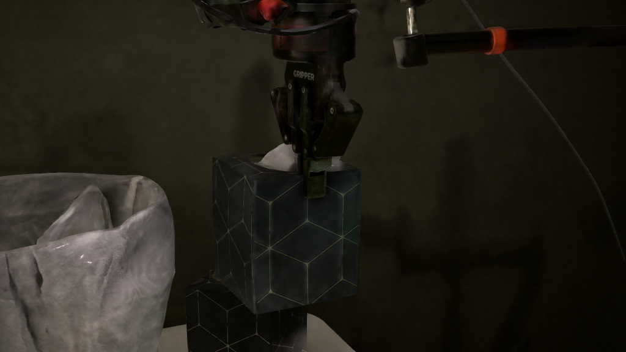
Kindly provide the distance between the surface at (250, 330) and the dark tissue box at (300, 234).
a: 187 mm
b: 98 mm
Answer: a: 187 mm
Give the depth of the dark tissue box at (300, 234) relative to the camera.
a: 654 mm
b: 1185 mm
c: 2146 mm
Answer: a: 654 mm
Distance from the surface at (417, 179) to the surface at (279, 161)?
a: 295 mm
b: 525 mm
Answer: b: 525 mm
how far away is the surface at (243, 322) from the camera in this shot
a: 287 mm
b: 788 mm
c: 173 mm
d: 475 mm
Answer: b: 788 mm
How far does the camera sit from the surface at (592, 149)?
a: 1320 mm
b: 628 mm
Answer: a: 1320 mm
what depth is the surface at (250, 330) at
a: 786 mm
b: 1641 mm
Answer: a: 786 mm
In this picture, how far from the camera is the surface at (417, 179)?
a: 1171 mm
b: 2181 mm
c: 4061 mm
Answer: a: 1171 mm
